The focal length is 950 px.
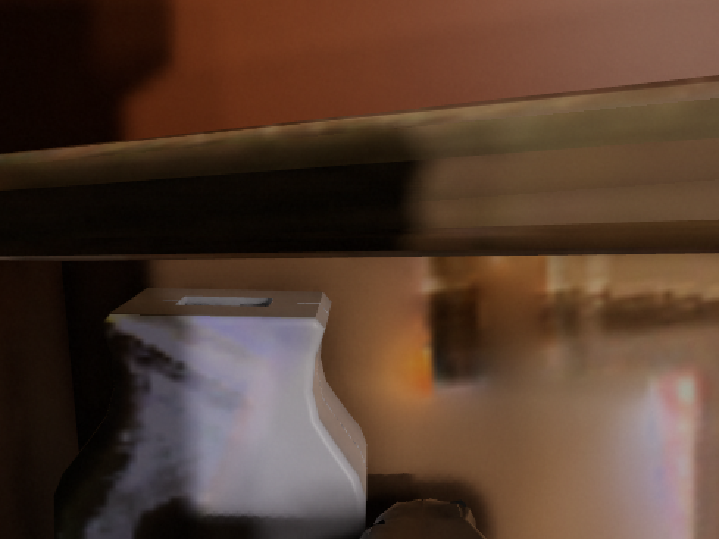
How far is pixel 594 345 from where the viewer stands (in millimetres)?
99

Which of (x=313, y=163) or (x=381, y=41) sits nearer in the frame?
(x=313, y=163)

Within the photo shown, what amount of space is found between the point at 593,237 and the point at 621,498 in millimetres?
73

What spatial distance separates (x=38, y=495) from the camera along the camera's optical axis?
0.288ft

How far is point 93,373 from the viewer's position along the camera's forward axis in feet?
0.327

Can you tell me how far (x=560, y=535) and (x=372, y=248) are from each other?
0.071 metres

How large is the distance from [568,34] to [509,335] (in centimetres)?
3.7

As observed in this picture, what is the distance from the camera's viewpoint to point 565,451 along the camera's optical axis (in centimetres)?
10.0

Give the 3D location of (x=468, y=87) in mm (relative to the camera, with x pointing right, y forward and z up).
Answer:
(13, 110, 21)

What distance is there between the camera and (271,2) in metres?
0.109

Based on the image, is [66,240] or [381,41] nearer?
[66,240]

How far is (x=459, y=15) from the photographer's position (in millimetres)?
109

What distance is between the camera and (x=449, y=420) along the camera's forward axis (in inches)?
3.94

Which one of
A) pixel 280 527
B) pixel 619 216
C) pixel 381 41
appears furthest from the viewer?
pixel 381 41

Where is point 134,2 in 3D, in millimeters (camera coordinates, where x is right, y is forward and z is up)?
(-25, 109, 30)

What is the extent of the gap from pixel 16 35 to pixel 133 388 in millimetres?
48

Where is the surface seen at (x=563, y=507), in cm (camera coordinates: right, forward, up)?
(2.2, 10.1, -2.6)

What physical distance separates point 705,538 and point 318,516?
45 millimetres

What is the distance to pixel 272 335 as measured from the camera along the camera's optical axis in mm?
83

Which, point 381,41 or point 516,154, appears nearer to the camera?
point 516,154

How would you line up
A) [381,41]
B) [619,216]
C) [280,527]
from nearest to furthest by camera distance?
[619,216], [280,527], [381,41]

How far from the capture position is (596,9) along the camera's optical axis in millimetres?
108
